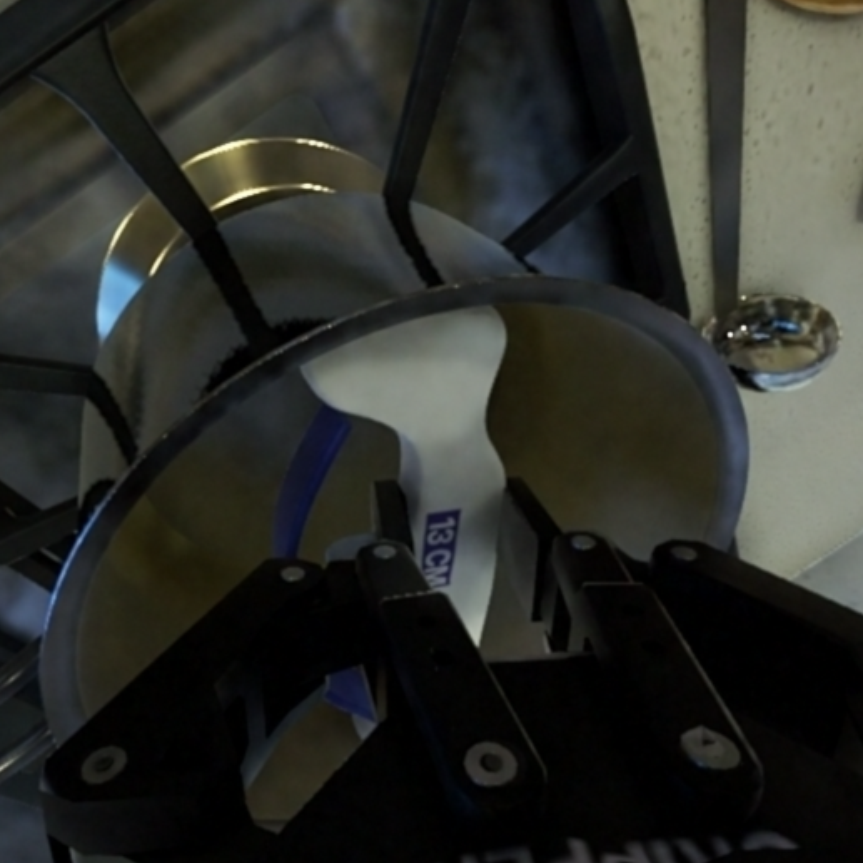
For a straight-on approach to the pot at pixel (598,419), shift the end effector 0.057 m right and 0.014 m up.
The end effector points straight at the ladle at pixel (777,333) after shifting 0.209 m right and 0.020 m up.
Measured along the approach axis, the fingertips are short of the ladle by 0.161 m.
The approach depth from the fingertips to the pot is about 0.034 m.
